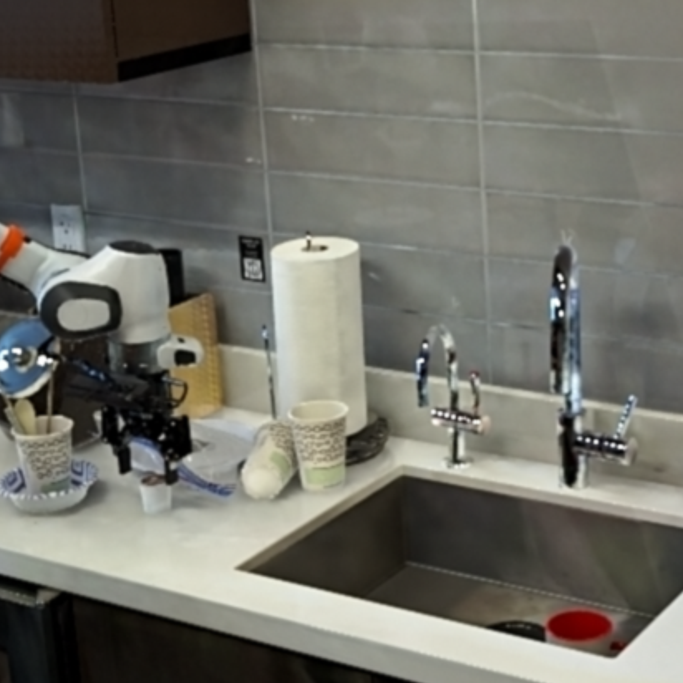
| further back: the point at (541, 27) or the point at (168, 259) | the point at (168, 259) |
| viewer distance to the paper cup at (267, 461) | 2.55 m |
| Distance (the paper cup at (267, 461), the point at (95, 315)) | 0.34 m |
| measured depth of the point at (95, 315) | 2.41 m |
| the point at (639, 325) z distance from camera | 2.50 m |
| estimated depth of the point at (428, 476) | 2.66 m |
